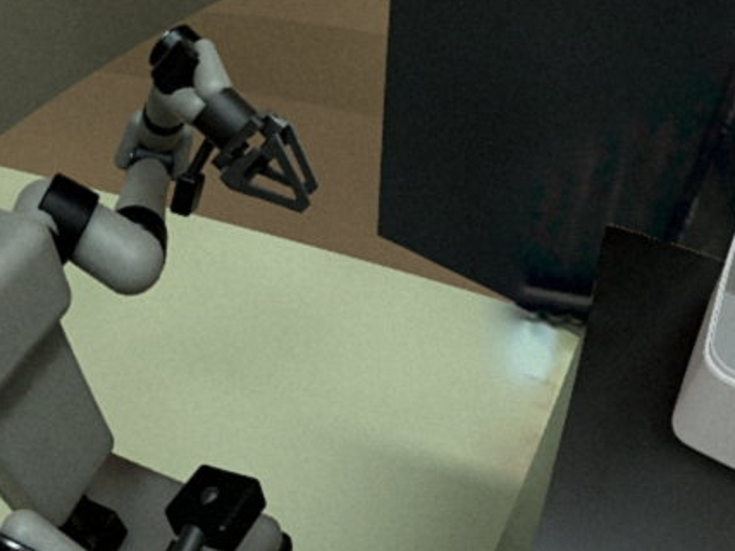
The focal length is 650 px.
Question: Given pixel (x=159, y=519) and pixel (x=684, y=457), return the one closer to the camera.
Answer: pixel (x=684, y=457)

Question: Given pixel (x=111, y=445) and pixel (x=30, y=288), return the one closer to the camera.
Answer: pixel (x=30, y=288)

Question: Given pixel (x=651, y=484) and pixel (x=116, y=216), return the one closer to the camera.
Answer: pixel (x=651, y=484)

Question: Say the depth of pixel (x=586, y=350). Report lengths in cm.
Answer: around 59.1 centimetres

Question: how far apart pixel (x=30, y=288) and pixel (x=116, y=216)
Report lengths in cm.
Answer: around 15.6 centimetres

